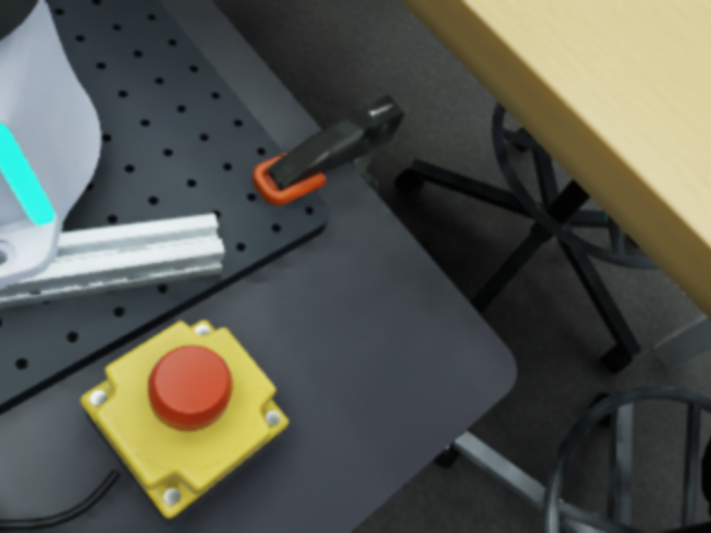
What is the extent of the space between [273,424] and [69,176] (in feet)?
0.52

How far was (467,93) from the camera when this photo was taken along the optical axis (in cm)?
176.3

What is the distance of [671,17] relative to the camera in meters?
0.37

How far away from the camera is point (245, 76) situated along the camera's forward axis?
46.1 centimetres

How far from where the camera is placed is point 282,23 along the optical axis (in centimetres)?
172.3

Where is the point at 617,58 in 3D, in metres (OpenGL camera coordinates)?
(0.136, 0.108, -0.338)

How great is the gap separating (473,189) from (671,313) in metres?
0.59

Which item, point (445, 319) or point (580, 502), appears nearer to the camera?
point (445, 319)

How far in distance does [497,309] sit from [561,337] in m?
0.16

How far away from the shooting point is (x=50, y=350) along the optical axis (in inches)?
12.85

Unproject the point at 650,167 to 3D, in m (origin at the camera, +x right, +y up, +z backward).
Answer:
(0.138, 0.046, -0.305)

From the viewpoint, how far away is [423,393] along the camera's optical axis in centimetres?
38.2

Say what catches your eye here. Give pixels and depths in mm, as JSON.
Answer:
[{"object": "emergency stop", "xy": [206, 389], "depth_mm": 264}, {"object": "chair", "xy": [563, 217], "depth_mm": 1387}]

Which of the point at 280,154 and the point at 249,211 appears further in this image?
the point at 280,154

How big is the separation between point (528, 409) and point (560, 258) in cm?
40.3

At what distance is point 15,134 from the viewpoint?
0.27 m

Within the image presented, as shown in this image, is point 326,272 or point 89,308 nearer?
point 89,308

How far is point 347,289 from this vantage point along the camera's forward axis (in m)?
0.40
